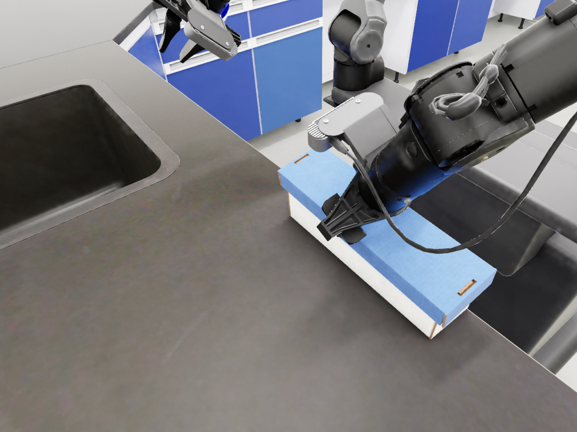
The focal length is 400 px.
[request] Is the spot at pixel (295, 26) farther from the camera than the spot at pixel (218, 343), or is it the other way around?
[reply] The spot at pixel (295, 26)
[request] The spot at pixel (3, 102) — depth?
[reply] 0.949 m
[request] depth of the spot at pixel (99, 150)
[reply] 1.126 m
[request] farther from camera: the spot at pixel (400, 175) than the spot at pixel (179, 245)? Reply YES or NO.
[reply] NO
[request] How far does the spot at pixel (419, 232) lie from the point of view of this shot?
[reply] 0.455 m
